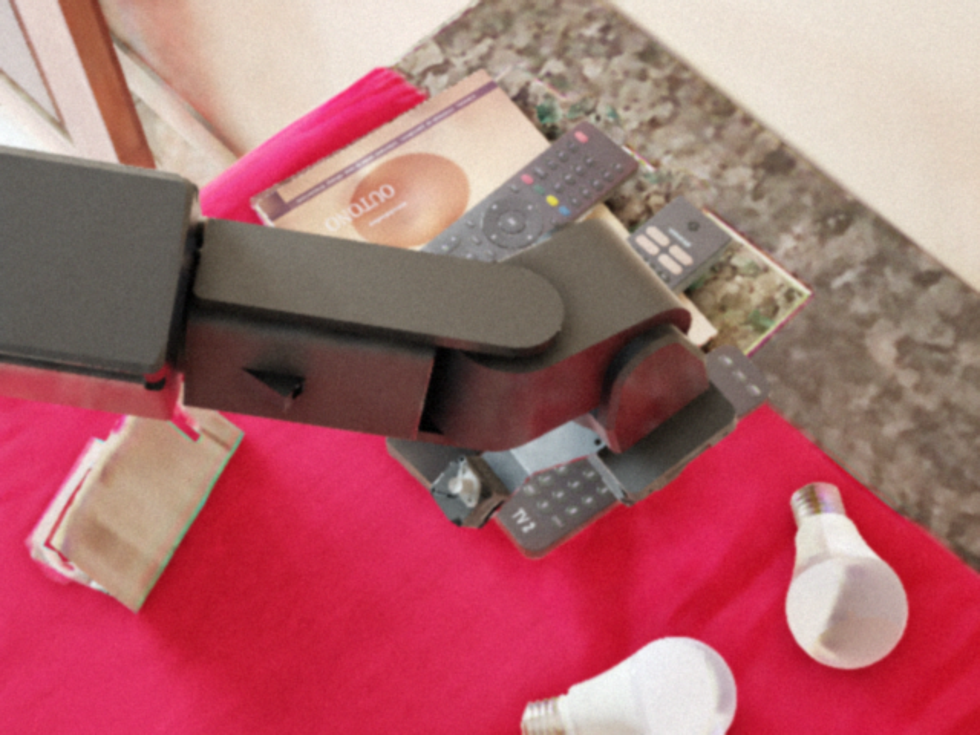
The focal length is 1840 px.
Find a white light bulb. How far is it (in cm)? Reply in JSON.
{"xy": [833, 601], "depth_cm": 90.6}
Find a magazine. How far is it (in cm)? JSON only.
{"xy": [254, 204], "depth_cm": 109.4}
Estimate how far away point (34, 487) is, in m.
1.021
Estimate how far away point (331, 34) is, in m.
1.542
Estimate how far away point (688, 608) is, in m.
0.966
